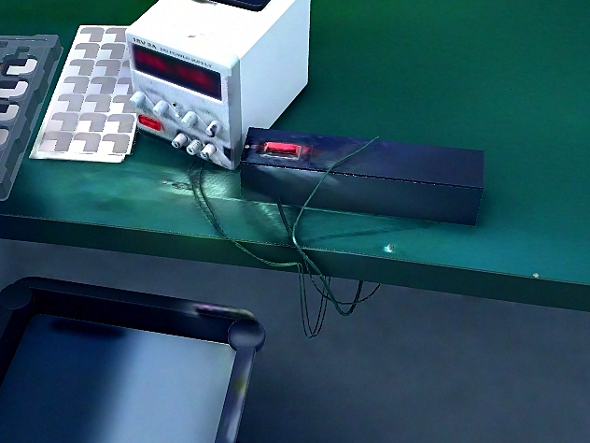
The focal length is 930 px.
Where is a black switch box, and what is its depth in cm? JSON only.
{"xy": [409, 184], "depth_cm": 94.2}
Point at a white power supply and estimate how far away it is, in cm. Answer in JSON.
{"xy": [178, 79], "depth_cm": 99.5}
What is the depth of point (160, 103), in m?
1.03
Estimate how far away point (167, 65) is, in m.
0.99
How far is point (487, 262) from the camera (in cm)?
92.6
